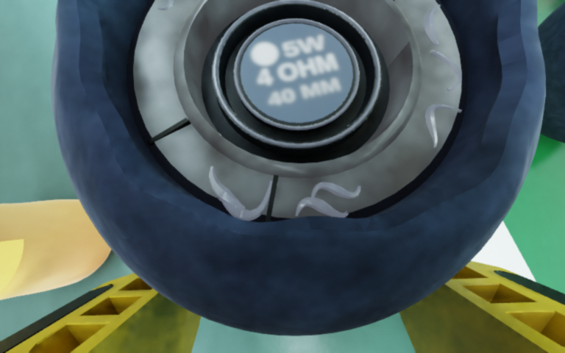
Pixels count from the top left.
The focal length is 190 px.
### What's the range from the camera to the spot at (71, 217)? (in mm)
105

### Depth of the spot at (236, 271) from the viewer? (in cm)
2.3

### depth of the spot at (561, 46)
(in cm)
12.4

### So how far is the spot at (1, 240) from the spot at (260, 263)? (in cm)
12.8

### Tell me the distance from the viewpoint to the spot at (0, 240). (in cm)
7.7

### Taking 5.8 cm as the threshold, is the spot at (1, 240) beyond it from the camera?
yes

